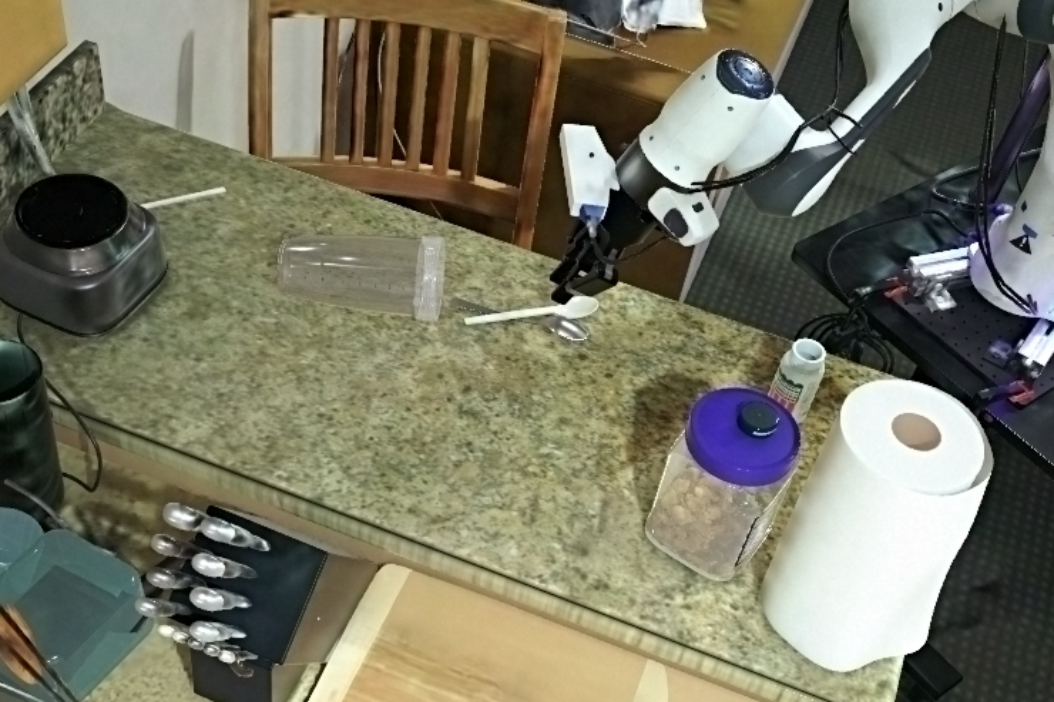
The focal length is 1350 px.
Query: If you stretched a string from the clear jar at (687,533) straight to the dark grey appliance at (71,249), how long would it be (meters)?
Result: 0.74 m
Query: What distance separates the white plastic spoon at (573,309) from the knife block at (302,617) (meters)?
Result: 0.59 m
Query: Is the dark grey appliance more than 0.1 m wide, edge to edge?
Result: Yes
